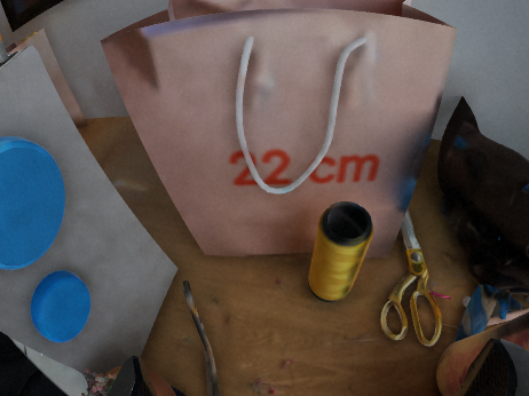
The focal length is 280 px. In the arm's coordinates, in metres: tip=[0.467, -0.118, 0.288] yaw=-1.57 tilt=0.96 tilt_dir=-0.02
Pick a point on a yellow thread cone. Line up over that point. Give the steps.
Yellow thread cone: at (329, 274)
Where the gripper would land: (303, 371)
Error right in the image ≈ 0.021 m
Error up in the image ≈ 0.079 m
Image right, in the arm's axes = (cos(yaw), sin(yaw)) = (cos(-1.57), sin(-1.57)) = (0.001, -1.000)
Image up, in the arm's axes = (-sin(yaw), cos(yaw)) = (1.000, 0.001)
Move = error right * image right + error up * image up = 0.021 * (0.001, -1.000) + 0.079 * (1.000, 0.001) = (0.079, -0.021) m
New position = tip + move = (0.467, -0.118) + (0.079, -0.021) = (0.546, -0.139) m
Distance to move = sqrt(0.079^2 + (-0.021)^2) = 0.082 m
Lined up before moving (within 0.02 m)? 0.082 >= 0.02, so no
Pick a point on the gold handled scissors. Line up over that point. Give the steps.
Gold handled scissors: at (412, 266)
Where the gripper would land: (303, 371)
Error right in the image ≈ 0.130 m
Error up in the image ≈ 0.114 m
Image right, in the arm's axes = (cos(yaw), sin(yaw)) = (cos(-1.57), sin(-1.57)) = (0.001, -1.000)
Image up, in the arm's axes = (-sin(yaw), cos(yaw)) = (1.000, 0.001)
Move = error right * image right + error up * image up = 0.130 * (0.001, -1.000) + 0.114 * (1.000, 0.001) = (0.114, -0.130) m
New position = tip + move = (0.467, -0.118) + (0.114, -0.130) = (0.581, -0.248) m
Distance to move = sqrt(0.114^2 + (-0.130)^2) = 0.173 m
Lined up before moving (within 0.02 m)? 0.173 >= 0.02, so no
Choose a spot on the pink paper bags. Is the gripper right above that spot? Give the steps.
Pink paper bags: at (271, 136)
Where the gripper would land: (303, 371)
Error right in the image ≈ -0.025 m
Error up in the image ≈ 0.147 m
Image right, in the arm's axes = (cos(yaw), sin(yaw)) = (cos(-1.57), sin(-1.57)) = (0.001, -1.000)
Image up, in the arm's axes = (-sin(yaw), cos(yaw)) = (1.000, 0.001)
Move = error right * image right + error up * image up = -0.025 * (0.001, -1.000) + 0.147 * (1.000, 0.001) = (0.147, 0.025) m
New position = tip + move = (0.467, -0.118) + (0.147, 0.025) = (0.614, -0.093) m
Distance to move = sqrt(0.147^2 + 0.025^2) = 0.149 m
Lined up (within 0.02 m)? 0.149 >= 0.02, so no
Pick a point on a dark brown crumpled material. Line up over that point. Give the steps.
Dark brown crumpled material: at (468, 163)
Where the gripper would land: (303, 371)
Error right in the image ≈ 0.220 m
Error up in the image ≈ 0.231 m
Image right, in the arm's axes = (cos(yaw), sin(yaw)) = (cos(-1.57), sin(-1.57)) = (0.001, -1.000)
Image up, in the arm's axes = (-sin(yaw), cos(yaw)) = (1.000, 0.001)
Move = error right * image right + error up * image up = 0.220 * (0.001, -1.000) + 0.231 * (1.000, 0.001) = (0.231, -0.220) m
New position = tip + move = (0.467, -0.118) + (0.231, -0.220) = (0.698, -0.338) m
Distance to move = sqrt(0.231^2 + (-0.220)^2) = 0.319 m
Lined up before moving (within 0.02 m)? 0.319 >= 0.02, so no
